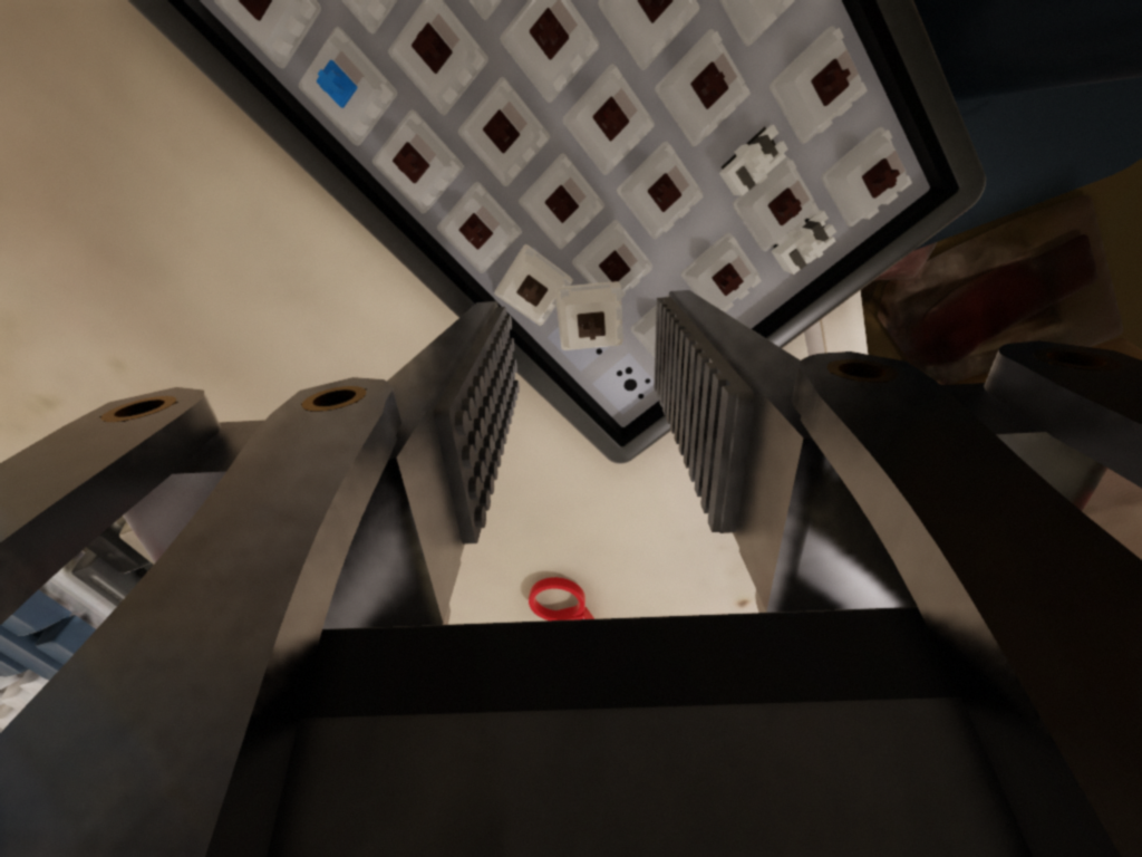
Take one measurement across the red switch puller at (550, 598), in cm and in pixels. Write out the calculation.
Actual size ≈ 2.6 cm
Edge pixels: (528, 598), (585, 598)
Size in pixels = 585 − 528 = 57 px
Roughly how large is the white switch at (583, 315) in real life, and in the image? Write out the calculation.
Actual size ≈ 1.5 cm
Edge pixels: (557, 318), (622, 312)
Size in pixels = √((622 − 557)² + (318 − 312)²) = 65 px
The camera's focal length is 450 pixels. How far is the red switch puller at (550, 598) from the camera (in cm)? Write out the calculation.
Distance = focal length × actual size / size in pixels = 450 × 2.6 / 57 = 20.5 cm
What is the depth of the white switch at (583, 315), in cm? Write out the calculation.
Distance = focal length × actual size / size in pixels = 450 × 1.5 / 65 = 10.4 cm
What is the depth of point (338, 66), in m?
0.093
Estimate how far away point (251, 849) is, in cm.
1.6
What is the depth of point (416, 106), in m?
0.101
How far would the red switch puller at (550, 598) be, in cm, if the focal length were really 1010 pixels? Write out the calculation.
Distance = focal length × actual size / size in pixels = 1010 × 2.6 / 57 = 46.1 cm
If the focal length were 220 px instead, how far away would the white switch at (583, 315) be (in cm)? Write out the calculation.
Distance = focal length × actual size / size in pixels = 220 × 1.5 / 65 = 5.1 cm
